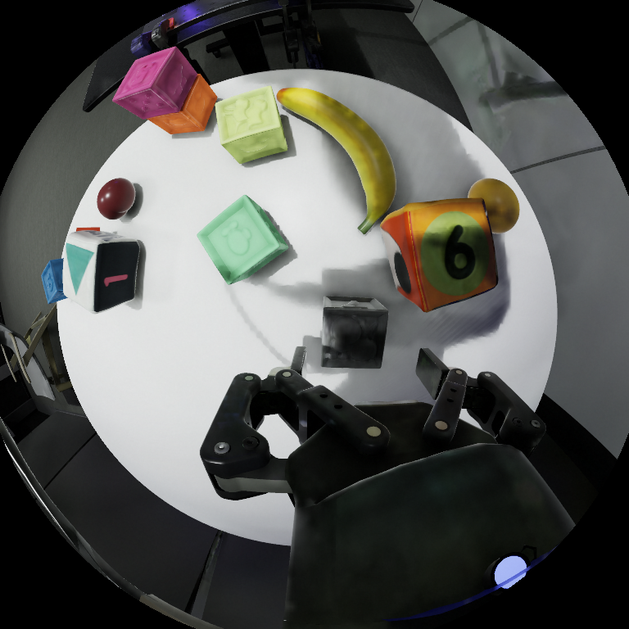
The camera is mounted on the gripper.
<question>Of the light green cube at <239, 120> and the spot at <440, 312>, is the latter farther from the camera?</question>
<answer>yep</answer>
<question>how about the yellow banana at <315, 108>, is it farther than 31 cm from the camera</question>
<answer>nope</answer>
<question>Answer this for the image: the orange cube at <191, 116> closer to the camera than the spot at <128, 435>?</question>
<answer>yep</answer>
